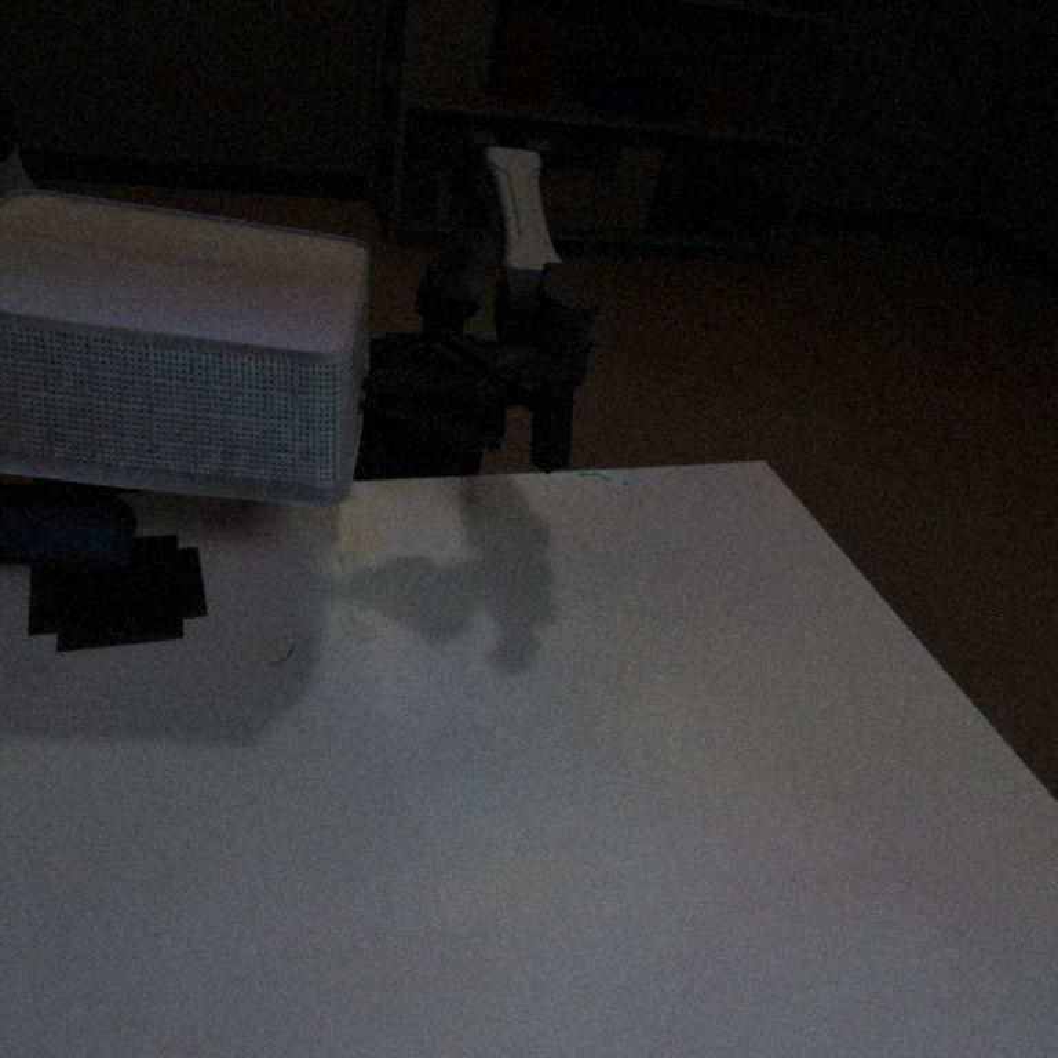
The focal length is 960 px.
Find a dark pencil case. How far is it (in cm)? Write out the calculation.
Pixel: (36, 515)
Edge pixels: (64, 567), (70, 487)
Size in pixels = sqrt((70 - 64)**2 + (567 - 487)**2) = 80 px
Real size ~ 7.3 cm
Distance = focal length * real size / size in pixels = 960 * 7.3 / 80 = 87.6 cm
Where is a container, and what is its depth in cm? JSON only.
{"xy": [283, 296], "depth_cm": 77.7}
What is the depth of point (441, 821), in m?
0.730
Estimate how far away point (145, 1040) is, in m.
0.575
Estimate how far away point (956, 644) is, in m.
2.233
